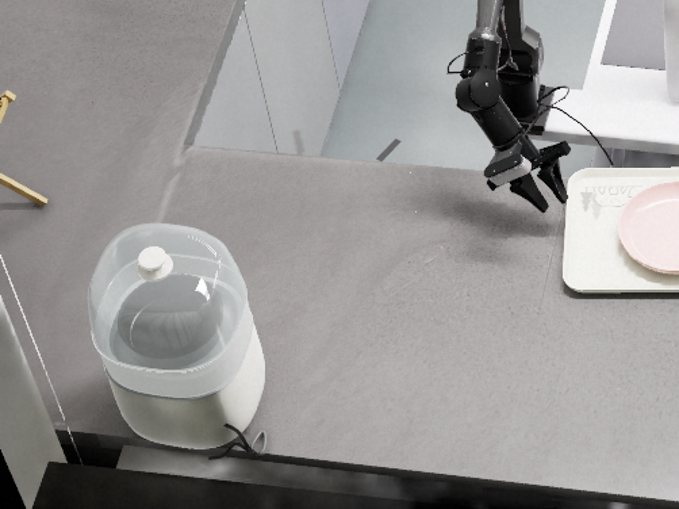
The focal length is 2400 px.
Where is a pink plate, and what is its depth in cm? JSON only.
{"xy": [648, 221], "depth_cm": 407.1}
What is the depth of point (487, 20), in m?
3.963
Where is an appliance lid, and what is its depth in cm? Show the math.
Position in the image: (194, 291)
Edge pixels: (88, 297), (245, 297)
Apparent size = 245 - 88 = 157 px
Actual size ~ 24.2 cm
Distance from the camera = focal length * actual size / apparent size = 2400 * 24.2 / 157 = 369.9 cm
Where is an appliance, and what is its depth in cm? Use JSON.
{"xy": [149, 379], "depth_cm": 369.1}
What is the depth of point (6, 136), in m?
4.318
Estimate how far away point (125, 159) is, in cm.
426.1
